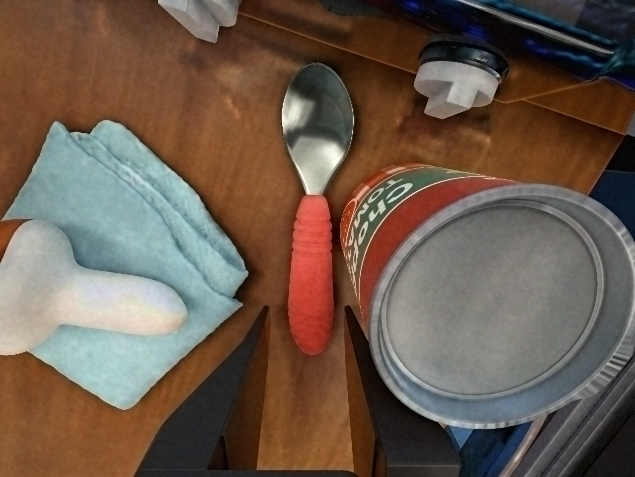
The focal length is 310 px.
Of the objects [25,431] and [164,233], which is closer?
[164,233]

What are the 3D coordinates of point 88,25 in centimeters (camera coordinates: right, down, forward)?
(-9.4, -8.7, 12.8)

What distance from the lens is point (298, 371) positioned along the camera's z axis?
17.9cm

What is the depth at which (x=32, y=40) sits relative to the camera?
0.423 feet

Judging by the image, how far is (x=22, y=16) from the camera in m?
0.126

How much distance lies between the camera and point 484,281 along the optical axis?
0.078 metres

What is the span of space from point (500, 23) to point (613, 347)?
8.9 cm

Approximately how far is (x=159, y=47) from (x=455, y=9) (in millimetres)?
115

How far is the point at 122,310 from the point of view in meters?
0.128

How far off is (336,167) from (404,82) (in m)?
0.047

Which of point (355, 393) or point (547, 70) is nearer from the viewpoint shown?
point (547, 70)

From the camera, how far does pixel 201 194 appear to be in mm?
148

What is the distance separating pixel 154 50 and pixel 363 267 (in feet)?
0.414

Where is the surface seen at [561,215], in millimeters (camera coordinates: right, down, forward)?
(58, -5, 74)

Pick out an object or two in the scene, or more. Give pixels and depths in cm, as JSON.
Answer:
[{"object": "red-handled spoon", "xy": [330, 109], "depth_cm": 13.4}]

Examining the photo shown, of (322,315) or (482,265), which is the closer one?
(482,265)

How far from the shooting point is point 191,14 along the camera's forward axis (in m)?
0.094

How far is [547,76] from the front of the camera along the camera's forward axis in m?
0.097
